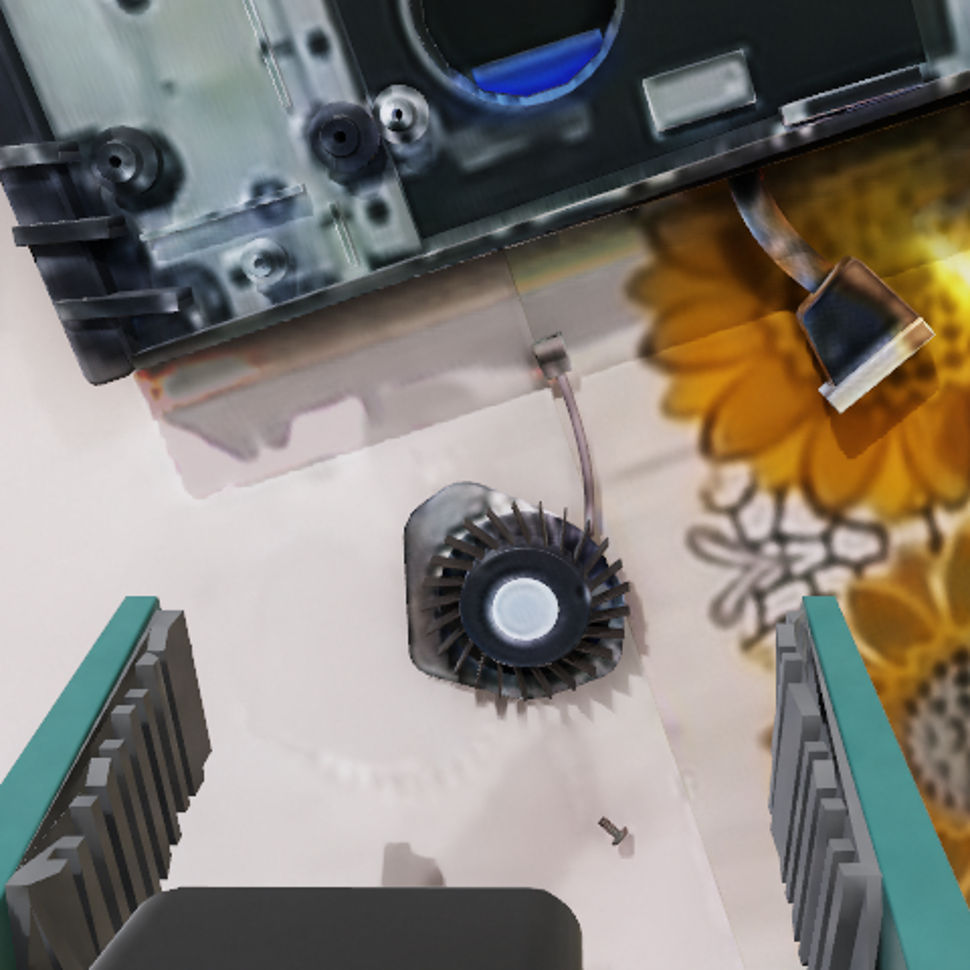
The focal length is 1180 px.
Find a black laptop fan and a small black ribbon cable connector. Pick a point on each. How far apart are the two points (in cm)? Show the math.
Black laptop fan: pixel (469, 554), depth ≈ 18.2 cm
Small black ribbon cable connector: pixel (831, 320), depth ≈ 17.3 cm
Difference in the image plane ≈ 6.4 cm
Depth difference = 18.2 − 17.3 = 0.9 cm
Straight-line distance = √(difference in the image plane² + depth difference²) = √(6.4² + 0.9²) = 6.5 cm
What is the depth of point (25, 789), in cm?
11.6
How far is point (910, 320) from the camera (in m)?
0.173
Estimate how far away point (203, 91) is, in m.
0.158
